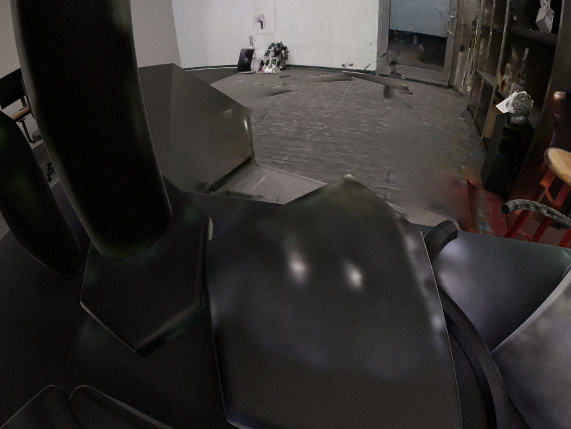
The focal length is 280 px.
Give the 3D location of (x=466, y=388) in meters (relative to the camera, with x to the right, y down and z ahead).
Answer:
(0.053, 0.052, 0.058)

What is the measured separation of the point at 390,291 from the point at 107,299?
0.306ft

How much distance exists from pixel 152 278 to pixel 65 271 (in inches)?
1.86

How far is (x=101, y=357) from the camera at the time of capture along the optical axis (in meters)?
0.072

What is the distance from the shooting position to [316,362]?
0.163 feet

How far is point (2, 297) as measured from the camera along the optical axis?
0.086 metres

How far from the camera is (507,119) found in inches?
44.92

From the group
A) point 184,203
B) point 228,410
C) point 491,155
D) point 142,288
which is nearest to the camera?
point 228,410

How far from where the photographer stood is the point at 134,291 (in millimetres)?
85

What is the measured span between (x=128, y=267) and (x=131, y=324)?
2.5cm

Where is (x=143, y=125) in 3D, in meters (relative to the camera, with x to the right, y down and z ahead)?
(-0.049, -0.030, 0.083)

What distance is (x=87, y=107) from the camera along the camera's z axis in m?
0.060

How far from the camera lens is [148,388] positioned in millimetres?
65

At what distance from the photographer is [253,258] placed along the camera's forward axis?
0.235ft

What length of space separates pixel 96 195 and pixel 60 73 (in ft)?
0.135

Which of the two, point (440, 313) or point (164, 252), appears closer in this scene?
point (440, 313)

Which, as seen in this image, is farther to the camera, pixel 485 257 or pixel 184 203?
pixel 184 203
